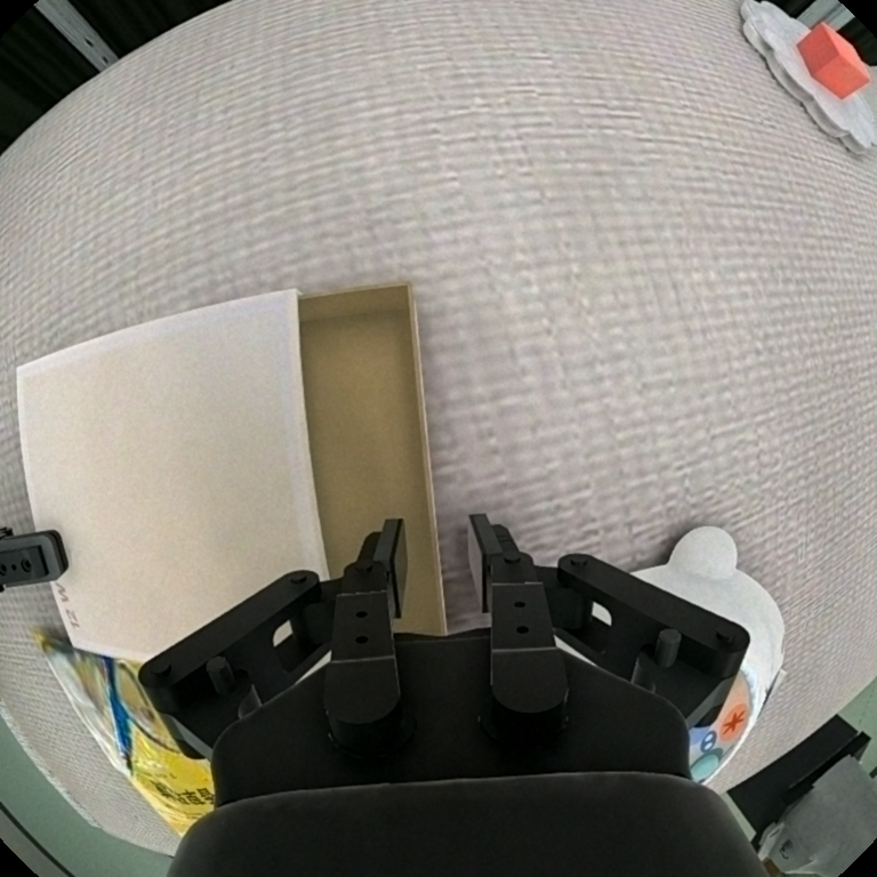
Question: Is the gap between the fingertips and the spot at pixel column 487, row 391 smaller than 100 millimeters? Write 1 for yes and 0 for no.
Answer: 1

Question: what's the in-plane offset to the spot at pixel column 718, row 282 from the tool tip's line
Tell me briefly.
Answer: Approximately 151 millimeters to the right and 118 millimeters up.

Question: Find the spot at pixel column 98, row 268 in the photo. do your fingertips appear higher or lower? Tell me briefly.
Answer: In the photo, the fingertips appear lower than the spot at pixel column 98, row 268.

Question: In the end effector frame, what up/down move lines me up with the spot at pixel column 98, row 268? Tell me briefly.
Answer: That's 133 millimeters up, gripper frame.

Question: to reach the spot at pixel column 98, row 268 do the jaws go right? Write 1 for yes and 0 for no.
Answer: 0

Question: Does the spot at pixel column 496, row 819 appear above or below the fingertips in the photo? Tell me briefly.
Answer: In the photo, the spot at pixel column 496, row 819 is below the fingertips.

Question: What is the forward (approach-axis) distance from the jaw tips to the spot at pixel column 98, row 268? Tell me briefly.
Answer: About 44 millimeters along the axis.

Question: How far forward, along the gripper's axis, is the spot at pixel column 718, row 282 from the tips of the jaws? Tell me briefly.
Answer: 40 millimeters or so.

